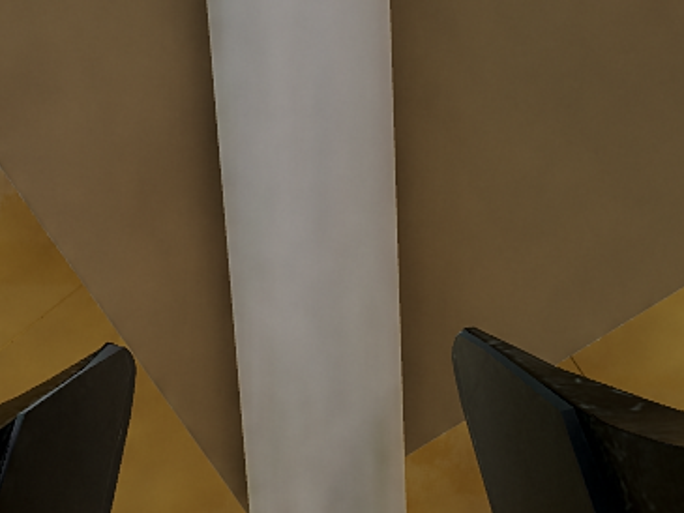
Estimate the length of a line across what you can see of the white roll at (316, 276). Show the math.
Real span ≈ 5.8 cm
Endpoints: (230, 280), (398, 274)
Apparent span = √((398 − 230)² + (280 − 274)²) = 168 px
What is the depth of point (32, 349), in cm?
37.9
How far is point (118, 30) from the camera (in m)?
0.214
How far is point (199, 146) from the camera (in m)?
0.223
